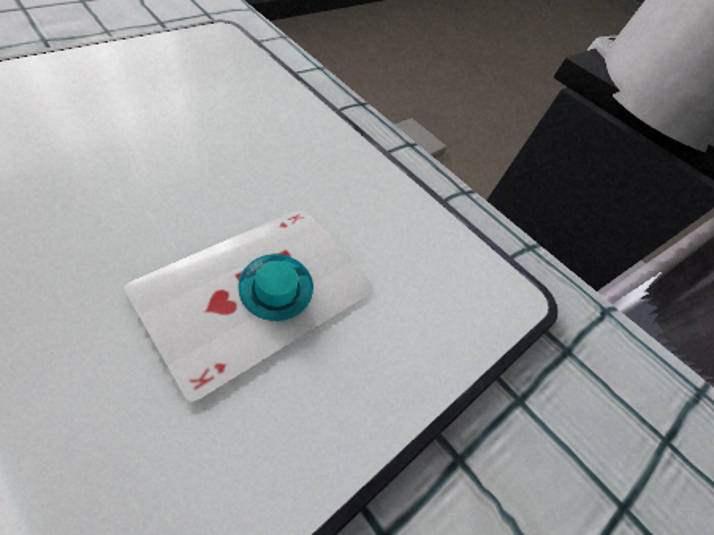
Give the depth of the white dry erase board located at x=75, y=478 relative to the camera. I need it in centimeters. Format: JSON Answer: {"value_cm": 10.3}
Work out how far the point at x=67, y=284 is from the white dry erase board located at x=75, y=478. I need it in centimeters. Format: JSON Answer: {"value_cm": 7.2}
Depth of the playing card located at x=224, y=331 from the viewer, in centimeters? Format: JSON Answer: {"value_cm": 13.6}
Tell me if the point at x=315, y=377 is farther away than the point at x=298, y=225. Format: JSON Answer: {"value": false}
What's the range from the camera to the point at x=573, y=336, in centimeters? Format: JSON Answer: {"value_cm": 18.2}
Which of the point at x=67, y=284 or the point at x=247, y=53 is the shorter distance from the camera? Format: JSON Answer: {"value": "point at x=67, y=284"}
